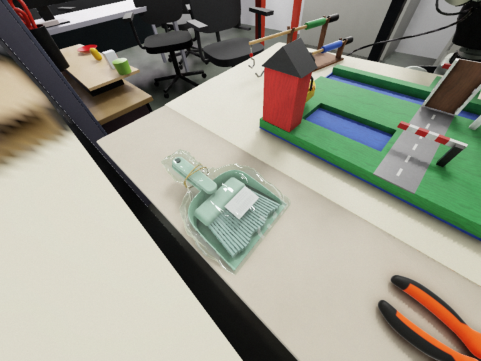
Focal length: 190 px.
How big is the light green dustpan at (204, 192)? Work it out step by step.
True span ≈ 21.1 cm
Edge pixels: (162, 159), (263, 238)
Span in the image = sqrt((263 - 162)^2 + (238 - 159)^2) = 128 px
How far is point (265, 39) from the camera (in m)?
0.55
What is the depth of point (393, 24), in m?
1.10
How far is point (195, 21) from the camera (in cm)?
146.2
